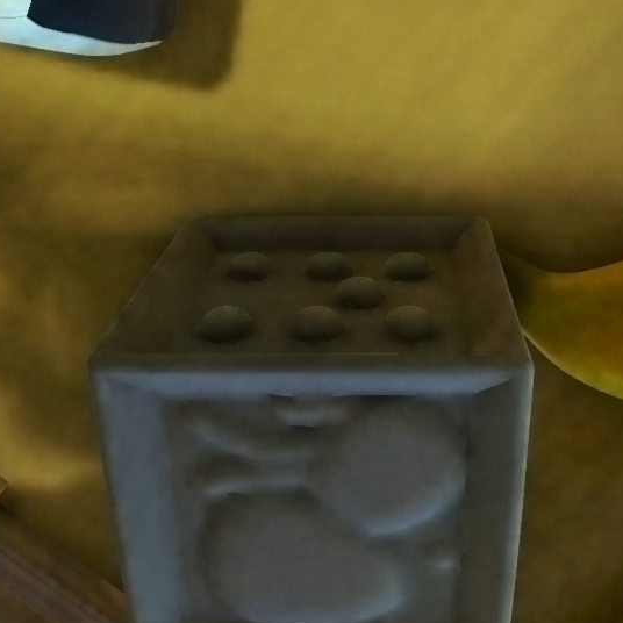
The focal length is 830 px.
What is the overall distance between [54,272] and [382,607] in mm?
90

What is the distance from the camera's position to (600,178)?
0.500ft

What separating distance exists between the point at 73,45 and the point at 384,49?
0.07 meters

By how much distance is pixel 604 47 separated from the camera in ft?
0.48

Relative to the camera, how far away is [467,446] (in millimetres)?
104

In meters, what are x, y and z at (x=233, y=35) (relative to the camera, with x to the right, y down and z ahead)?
(-0.014, -0.049, 0.149)

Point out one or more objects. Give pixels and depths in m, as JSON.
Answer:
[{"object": "grey brown block", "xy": [336, 350], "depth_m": 0.108}]

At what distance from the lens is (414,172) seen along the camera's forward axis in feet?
0.50

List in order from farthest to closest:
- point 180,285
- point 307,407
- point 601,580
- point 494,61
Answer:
point 601,580
point 494,61
point 180,285
point 307,407

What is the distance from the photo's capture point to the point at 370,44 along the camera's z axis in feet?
0.49

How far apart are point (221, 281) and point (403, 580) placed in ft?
0.17

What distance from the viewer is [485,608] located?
4.39 inches

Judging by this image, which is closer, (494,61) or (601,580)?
(494,61)

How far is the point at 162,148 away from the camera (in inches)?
6.08

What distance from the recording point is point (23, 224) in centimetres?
15.9

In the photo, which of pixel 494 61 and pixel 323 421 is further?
pixel 494 61

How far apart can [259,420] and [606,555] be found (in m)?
0.10

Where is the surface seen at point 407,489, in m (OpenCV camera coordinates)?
(0.012, 0.023, 0.106)
